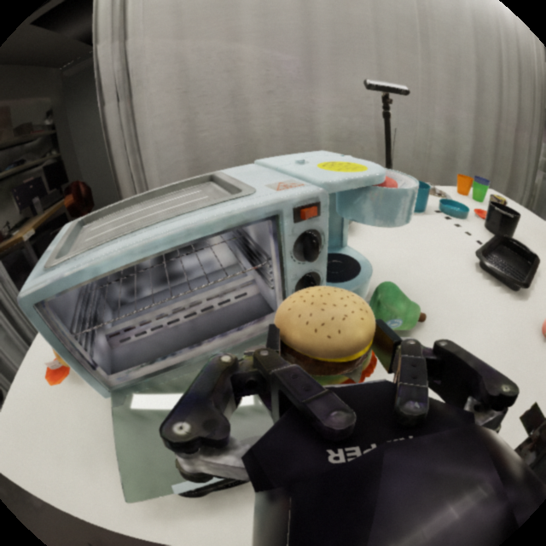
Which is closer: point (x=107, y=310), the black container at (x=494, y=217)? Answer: point (x=107, y=310)
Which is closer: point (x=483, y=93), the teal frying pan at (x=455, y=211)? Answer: the teal frying pan at (x=455, y=211)
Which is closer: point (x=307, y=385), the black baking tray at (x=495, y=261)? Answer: point (x=307, y=385)
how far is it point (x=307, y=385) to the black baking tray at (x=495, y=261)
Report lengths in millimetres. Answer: 622 mm
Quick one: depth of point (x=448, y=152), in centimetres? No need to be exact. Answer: 107 cm
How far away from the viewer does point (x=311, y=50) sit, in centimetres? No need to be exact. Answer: 75 cm
